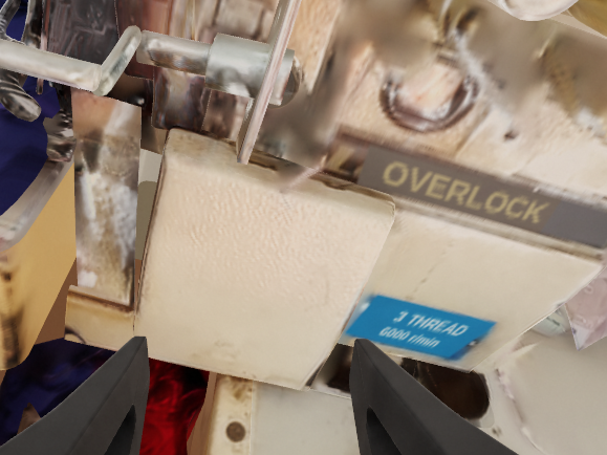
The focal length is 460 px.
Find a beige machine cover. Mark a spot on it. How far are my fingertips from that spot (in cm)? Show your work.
Where the fingertips would meet: at (250, 357), depth ≈ 10.9 cm
Beige machine cover: at (280, 224), depth ≈ 15.2 cm
Ahead = object depth - fingertip depth = 15.2 - 10.9 = 4.3 cm
Right of the fingertips ≈ 1.0 cm
Down from the fingertips ≈ -2.9 cm
Distance = sqrt(ahead^2 + right^2 + down^2) = sqrt(4.3^2 + 1.0^2 + (-2.9)^2) = 5.3 cm
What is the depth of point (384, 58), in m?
0.137
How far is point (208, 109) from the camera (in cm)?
14.9
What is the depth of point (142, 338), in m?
0.103
